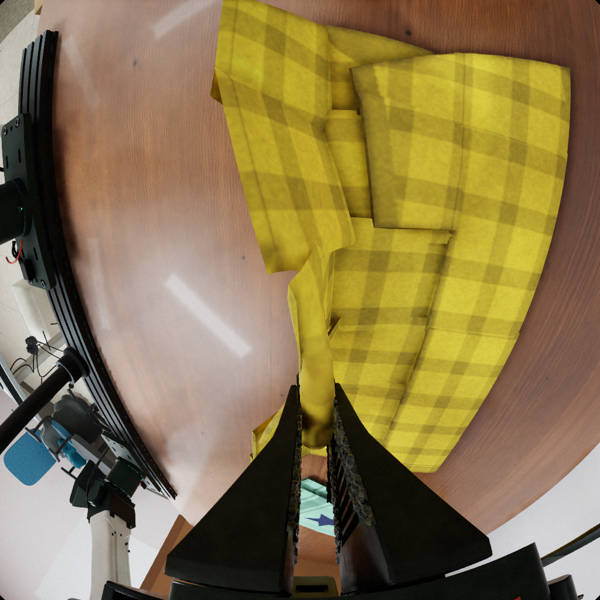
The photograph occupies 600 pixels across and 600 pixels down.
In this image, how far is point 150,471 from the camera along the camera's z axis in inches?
18.90

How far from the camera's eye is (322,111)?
13.6cm

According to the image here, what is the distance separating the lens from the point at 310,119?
0.430 feet

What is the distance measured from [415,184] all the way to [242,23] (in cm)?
12.2

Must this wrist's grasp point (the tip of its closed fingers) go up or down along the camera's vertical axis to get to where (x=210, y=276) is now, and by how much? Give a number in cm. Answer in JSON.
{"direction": "up", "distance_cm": 5.7}

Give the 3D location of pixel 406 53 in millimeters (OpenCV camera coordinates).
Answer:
(62, -144, 118)

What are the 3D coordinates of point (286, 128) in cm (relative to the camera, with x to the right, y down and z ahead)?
(-0.6, -7.4, 11.0)

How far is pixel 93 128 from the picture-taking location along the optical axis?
184 mm

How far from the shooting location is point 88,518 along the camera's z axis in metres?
0.296

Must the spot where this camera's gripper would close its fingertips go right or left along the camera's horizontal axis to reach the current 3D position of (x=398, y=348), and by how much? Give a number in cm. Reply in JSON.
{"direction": "right", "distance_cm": 6.9}

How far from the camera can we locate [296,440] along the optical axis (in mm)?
70

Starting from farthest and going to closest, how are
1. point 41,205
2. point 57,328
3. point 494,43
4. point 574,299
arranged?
1. point 57,328
2. point 41,205
3. point 574,299
4. point 494,43

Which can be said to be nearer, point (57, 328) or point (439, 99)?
point (439, 99)

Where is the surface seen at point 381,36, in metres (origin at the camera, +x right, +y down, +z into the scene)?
(0.047, -0.154, 0.115)

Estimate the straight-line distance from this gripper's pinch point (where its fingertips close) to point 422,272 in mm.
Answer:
116

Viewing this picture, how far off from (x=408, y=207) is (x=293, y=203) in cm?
8.2

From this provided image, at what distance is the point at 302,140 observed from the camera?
0.121 metres

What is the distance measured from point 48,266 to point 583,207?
0.493 m

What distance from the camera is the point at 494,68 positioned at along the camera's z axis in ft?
0.344

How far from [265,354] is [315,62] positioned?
22.6cm

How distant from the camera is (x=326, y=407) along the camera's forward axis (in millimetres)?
88

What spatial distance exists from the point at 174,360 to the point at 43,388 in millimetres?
209

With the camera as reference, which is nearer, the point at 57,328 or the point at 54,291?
the point at 54,291

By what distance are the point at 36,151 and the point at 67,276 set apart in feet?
0.503

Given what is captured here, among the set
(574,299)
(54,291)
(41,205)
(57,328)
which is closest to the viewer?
(574,299)

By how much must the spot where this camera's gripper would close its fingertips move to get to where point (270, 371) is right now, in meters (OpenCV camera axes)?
(-0.033, 0.029, 0.155)
